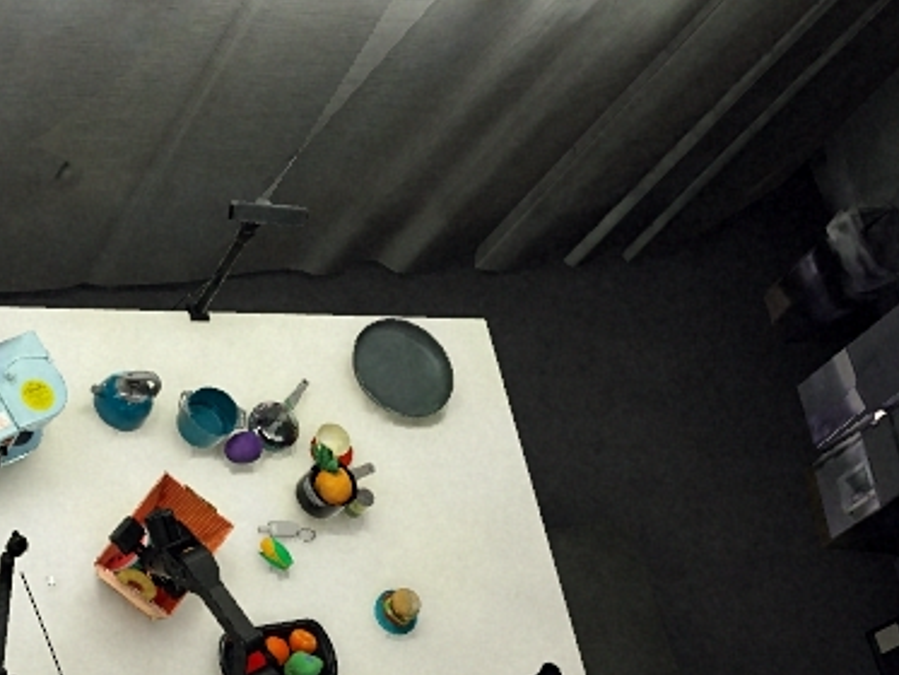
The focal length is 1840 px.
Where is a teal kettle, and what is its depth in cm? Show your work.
Pixel: (112, 411)
Opposite edges: (94, 401), (153, 401)
Span in the image = 153 - 94 = 59 px
True span ~ 12.0 cm
Distance = focal length * true span / span in the image = 1840 * 12.0 / 59 = 374.2 cm
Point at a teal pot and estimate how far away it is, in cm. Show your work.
Pixel: (213, 406)
Opposite edges: (176, 417), (245, 417)
Span in the image = 245 - 176 = 69 px
True span ~ 14.3 cm
Distance = focal length * true span / span in the image = 1840 * 14.3 / 69 = 381.3 cm
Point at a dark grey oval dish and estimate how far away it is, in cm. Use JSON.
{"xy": [396, 370], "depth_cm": 416.3}
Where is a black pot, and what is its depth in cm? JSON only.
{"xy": [307, 497], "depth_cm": 384.5}
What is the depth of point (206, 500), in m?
3.807
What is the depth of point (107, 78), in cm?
393.0
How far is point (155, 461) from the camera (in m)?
3.796
